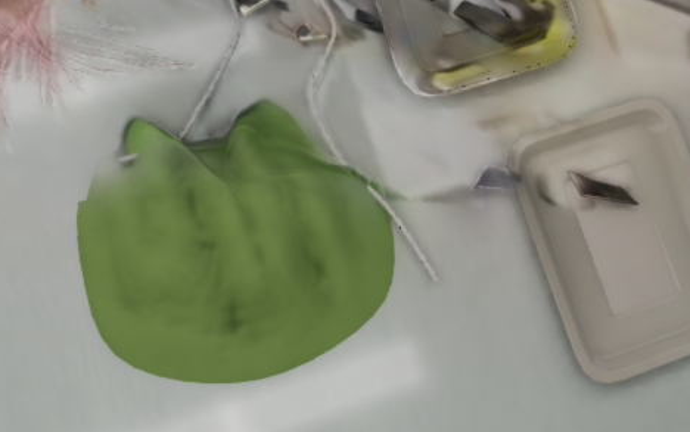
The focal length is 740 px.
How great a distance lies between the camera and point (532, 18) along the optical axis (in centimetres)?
74.6

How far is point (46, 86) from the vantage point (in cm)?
67.6

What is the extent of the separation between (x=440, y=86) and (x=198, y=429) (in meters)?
0.392

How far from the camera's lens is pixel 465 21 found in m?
0.740

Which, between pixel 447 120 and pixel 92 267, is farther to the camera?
pixel 447 120

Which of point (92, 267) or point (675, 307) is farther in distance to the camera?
point (675, 307)

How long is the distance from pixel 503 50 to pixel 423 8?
0.298 feet

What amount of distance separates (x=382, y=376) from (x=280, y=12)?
36.3cm

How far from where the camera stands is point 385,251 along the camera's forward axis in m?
0.701

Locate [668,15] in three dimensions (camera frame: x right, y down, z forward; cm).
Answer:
(33.9, -21.0, 77.9)

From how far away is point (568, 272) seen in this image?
28.47 inches

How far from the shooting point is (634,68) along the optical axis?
0.766 metres

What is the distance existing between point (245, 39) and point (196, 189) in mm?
160

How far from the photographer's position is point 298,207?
2.172ft

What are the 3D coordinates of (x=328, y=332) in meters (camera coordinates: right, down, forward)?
(-0.016, 0.107, 0.682)

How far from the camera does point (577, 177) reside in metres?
0.731

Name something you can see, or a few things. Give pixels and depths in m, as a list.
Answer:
- green bag (190, 218): 0.658 m
